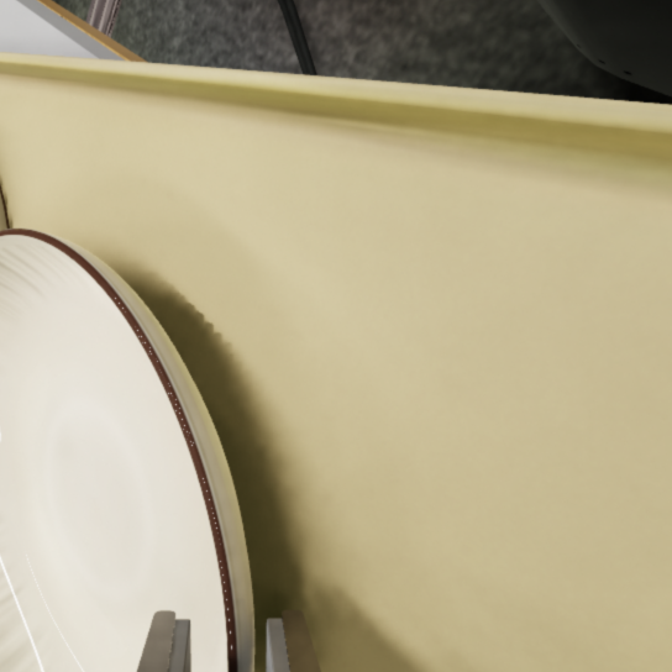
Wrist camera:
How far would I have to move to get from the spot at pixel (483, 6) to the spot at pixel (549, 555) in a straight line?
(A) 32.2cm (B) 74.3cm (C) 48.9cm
(B)
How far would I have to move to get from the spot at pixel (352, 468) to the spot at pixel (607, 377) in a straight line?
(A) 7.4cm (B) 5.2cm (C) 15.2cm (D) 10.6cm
(B)
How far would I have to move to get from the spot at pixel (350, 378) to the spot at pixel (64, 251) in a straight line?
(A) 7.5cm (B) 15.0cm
(A)
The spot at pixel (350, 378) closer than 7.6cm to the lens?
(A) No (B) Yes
(A)
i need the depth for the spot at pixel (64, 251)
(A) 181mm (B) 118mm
(B)
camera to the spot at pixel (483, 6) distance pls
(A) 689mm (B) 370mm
(A)
